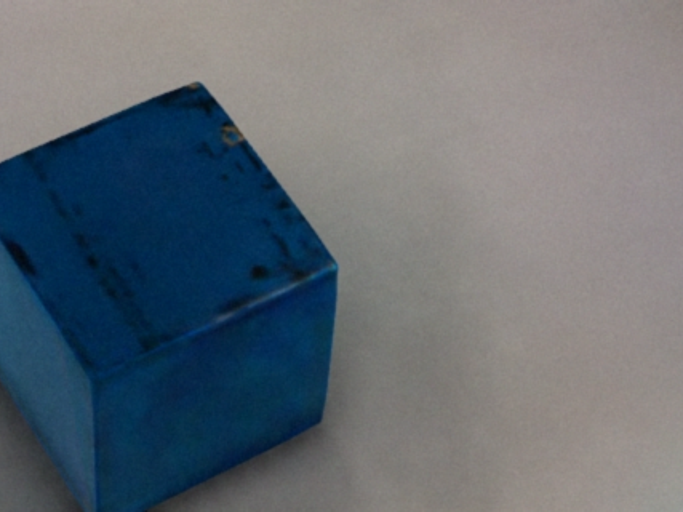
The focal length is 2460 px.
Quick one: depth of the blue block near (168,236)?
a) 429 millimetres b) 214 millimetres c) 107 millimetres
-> a
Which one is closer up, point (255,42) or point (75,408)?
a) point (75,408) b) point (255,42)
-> a
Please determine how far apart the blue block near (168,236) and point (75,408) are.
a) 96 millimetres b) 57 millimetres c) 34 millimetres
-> c
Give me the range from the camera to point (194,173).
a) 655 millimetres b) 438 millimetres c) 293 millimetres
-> b
